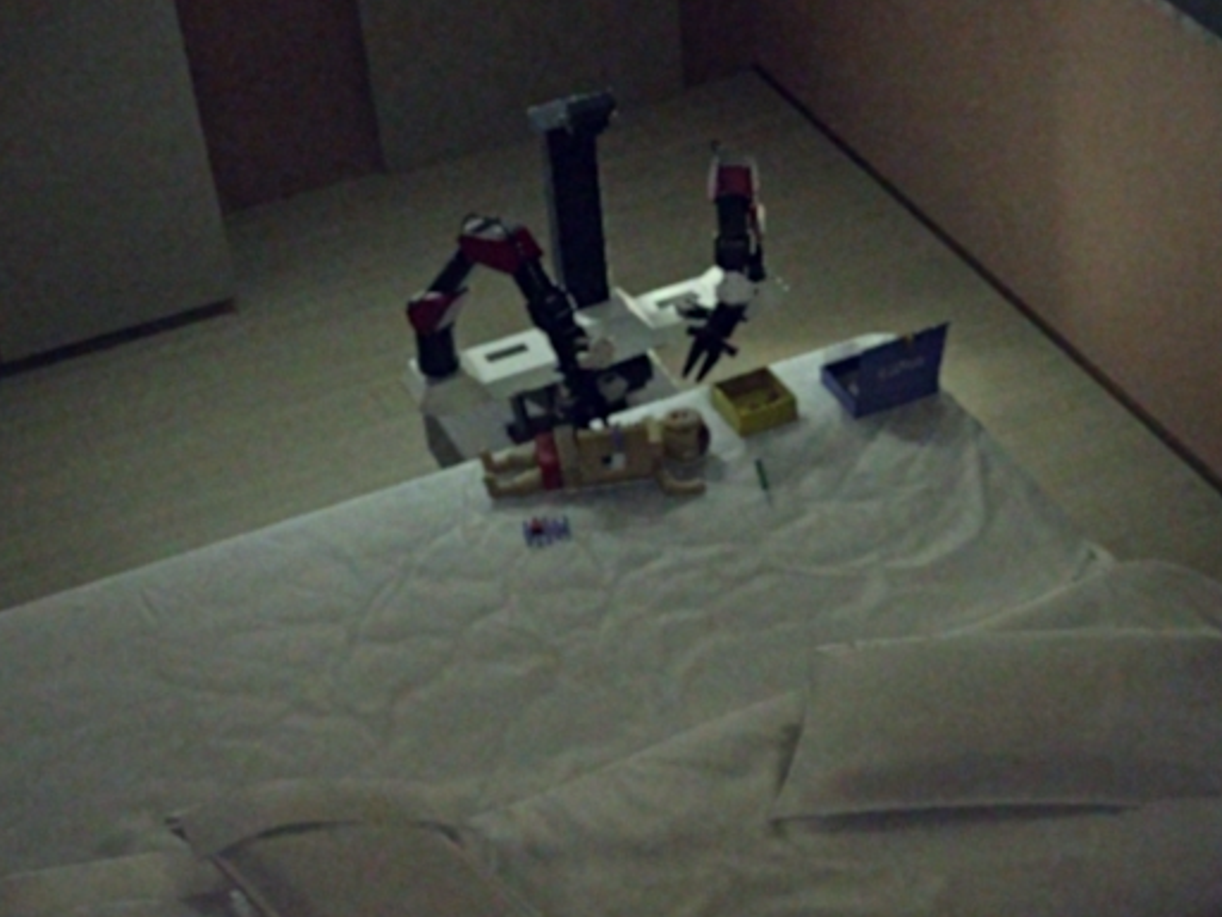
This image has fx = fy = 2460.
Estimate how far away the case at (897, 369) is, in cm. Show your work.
Physical size ≈ 23.4 cm
Opposite edges: (830, 393), (942, 355)
Apparent size = √((942 − 830)² + (393 − 355)²) = 118 px
Distance = focal length × physical size ÷ apparent size = 2460 × 23.4 ÷ 118 = 487.8 cm
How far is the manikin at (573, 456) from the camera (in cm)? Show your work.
Physical size ≈ 43.0 cm
Opposite edges: (479, 458), (706, 455)
Apparent size = √((706 − 479)² + (458 − 455)²) = 227 px
Distance = focal length × physical size ÷ apparent size = 2460 × 43.0 ÷ 227 = 466.0 cm
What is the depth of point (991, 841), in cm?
381.8
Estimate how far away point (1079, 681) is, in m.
3.929
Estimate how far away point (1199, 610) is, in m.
4.264
